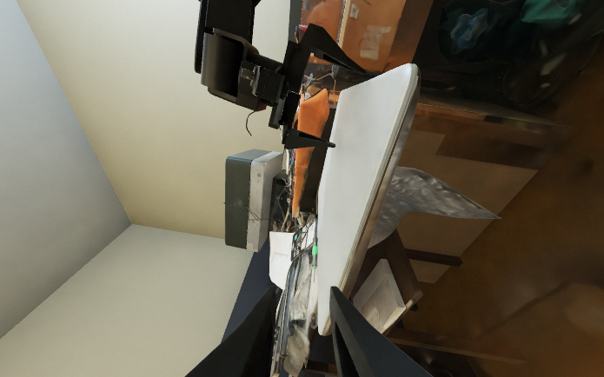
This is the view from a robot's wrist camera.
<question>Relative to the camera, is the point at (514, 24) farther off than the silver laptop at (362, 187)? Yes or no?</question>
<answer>yes</answer>
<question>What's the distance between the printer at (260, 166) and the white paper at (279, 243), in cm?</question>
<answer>34.6 centimetres</answer>
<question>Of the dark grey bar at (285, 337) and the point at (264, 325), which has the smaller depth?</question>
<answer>the point at (264, 325)</answer>
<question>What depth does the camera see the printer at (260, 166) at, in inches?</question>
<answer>33.9 inches</answer>
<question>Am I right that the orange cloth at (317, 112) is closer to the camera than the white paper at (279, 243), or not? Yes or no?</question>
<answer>yes</answer>
